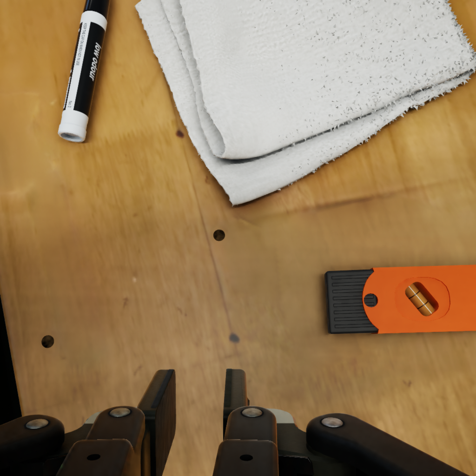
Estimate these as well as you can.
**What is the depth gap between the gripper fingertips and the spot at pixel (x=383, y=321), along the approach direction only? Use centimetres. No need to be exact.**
Estimated 15cm.

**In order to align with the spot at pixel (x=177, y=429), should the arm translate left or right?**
That's left.

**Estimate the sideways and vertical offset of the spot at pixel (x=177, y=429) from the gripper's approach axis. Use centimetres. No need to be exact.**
Move 3cm to the left and 8cm down.

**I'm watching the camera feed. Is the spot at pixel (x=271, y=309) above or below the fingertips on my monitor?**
The spot at pixel (x=271, y=309) appears above the fingertips in the picture.

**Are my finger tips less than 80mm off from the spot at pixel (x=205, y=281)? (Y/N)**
N

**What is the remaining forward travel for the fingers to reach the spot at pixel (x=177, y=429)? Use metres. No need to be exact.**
Roughly 0.15m ahead of the tips.

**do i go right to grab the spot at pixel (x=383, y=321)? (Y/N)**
Y

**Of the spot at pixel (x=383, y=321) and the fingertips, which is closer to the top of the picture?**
The spot at pixel (x=383, y=321) is closer to the top edge than the fingertips.

